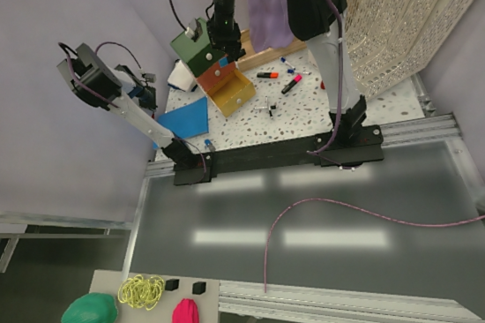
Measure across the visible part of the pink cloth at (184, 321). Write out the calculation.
True span ≈ 8.7 cm
Opposite edges: (171, 321), (199, 321)
Apparent span = 199 - 171 = 28 px
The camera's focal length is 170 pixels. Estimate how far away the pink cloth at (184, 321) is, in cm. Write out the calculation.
Depth = focal length * true span / apparent span = 170 * 8.7 / 28 = 52.8 cm
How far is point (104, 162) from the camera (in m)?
0.67
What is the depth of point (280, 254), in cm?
52.7
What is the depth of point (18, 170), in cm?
46.4
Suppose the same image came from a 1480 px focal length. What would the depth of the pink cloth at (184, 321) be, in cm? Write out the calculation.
Depth = focal length * true span / apparent span = 1480 * 8.7 / 28 = 459.9 cm
